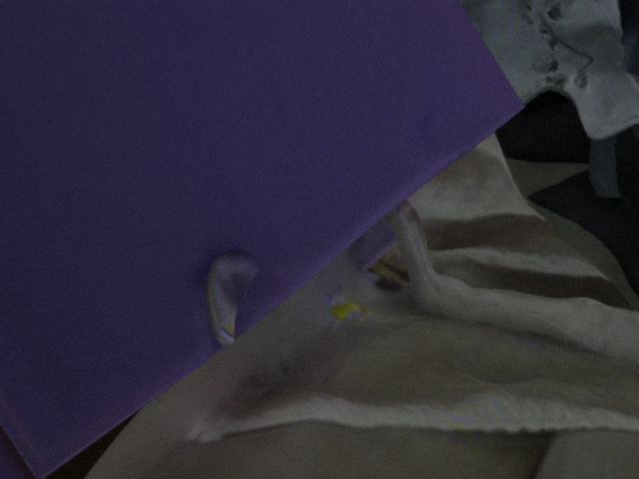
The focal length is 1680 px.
Is it more than 100 cm from the camera to the surface at (262, 251)? Write 1 for yes and 0 for no.
0

If I'm looking through this camera, how far away is the small curved shard at (225, 296) (centimetres)?
Approximately 46.4 cm

Tell me by how much the surface at (465, 329) is farther from the camera than the surface at (355, 238). Give it in centimetres.
Approximately 13.7 cm

Judging from the image, how far is the surface at (207, 362) from the small curved shard at (225, 296) (centimetres)?
Approximately 15.2 cm

Could you check which is nearer to the camera, the surface at (207, 362) or the surface at (106, 143)?
The surface at (106, 143)

